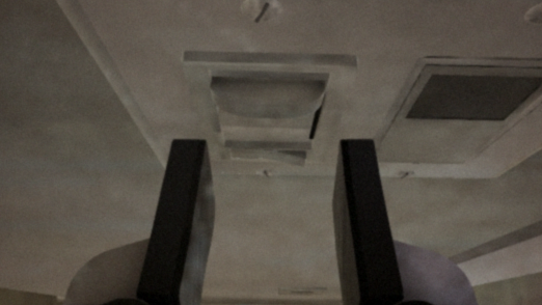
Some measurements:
depth from camera for the point at (x=47, y=220)
[1] 12.4 cm
[2] 8.1 cm
[3] 19.1 cm
[4] 29.4 cm
[4] 29.4 cm
Depth of the point at (x=458, y=161) from the viewer?
[1] 11.1 cm
[2] 15.8 cm
[2] 15.8 cm
how far away is the point at (x=59, y=137) from the camera in this shot
[1] 16.4 cm
[2] 32.3 cm
[1] 16.4 cm
